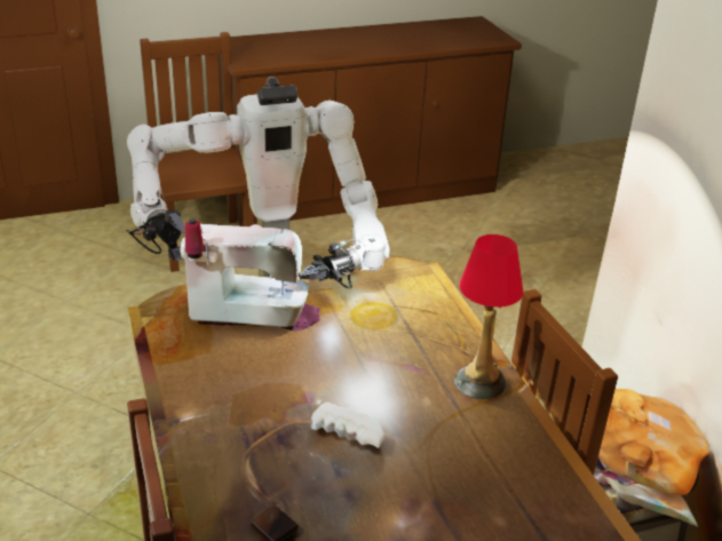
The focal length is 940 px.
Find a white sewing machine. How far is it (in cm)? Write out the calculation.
Pixel: (206, 283)
Edges: (240, 323), (247, 226)
Apparent span = √((247 − 240)² + (323 − 226)²) = 97 px
True span ≈ 30.0 cm
Distance from the camera = focal length × true span / apparent span = 940 × 30.0 / 97 = 290.7 cm
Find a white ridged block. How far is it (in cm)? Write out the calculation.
Pixel: (338, 420)
Edges: (313, 413), (384, 434)
Apparent span = √((384 − 313)² + (434 − 413)²) = 74 px
True span ≈ 19.8 cm
Distance from the camera = focal length × true span / apparent span = 940 × 19.8 / 74 = 251.5 cm
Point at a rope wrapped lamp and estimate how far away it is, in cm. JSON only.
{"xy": [494, 280], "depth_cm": 244.5}
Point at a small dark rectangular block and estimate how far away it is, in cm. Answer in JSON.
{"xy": [275, 519], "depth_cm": 222.8}
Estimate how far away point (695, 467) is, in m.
2.782
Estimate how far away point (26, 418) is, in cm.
371.5
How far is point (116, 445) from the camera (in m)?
3.605
